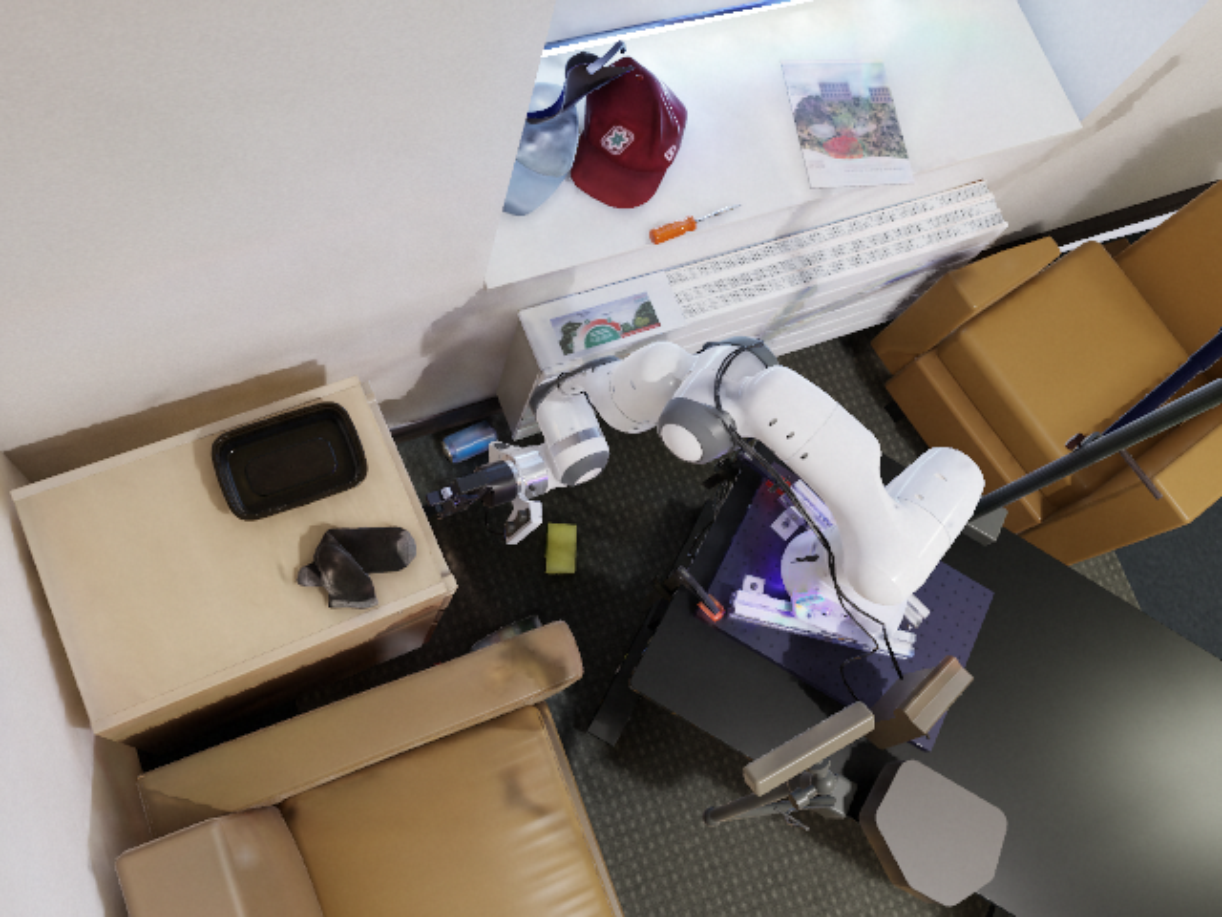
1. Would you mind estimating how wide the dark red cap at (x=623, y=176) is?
0.6 ft.
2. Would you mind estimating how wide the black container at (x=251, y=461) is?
0.5 ft.
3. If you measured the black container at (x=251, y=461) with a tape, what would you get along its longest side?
0.7 ft.
